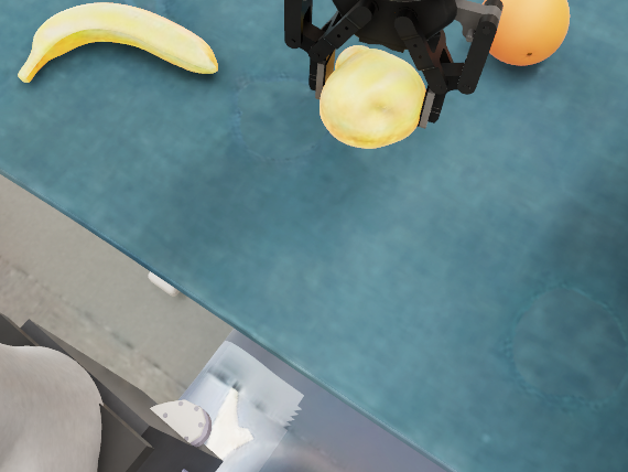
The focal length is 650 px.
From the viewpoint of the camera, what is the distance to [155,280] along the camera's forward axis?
4.251 feet

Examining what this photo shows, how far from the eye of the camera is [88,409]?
47.1 cm

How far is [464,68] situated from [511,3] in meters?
0.174

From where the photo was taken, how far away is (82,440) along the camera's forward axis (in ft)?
1.484

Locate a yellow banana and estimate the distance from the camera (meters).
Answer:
[117,22], 0.618 meters

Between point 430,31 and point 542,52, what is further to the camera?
point 542,52

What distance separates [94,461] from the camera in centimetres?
46.4

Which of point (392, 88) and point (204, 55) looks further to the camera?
point (204, 55)

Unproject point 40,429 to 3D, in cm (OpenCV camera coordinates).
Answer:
(-17.1, 12.1, 40.5)

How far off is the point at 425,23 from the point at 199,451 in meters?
0.487

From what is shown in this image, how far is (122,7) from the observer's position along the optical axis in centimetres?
61.8

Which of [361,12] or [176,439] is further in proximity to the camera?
[176,439]

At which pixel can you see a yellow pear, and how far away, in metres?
[375,98], 0.448 metres

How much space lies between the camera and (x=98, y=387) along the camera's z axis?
0.513m

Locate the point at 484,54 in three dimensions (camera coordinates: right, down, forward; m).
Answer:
(0.107, -0.114, 0.407)

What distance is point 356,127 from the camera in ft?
1.500

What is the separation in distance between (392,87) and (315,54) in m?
0.058

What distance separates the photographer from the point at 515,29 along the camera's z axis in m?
0.557

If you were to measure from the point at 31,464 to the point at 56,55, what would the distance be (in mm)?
408
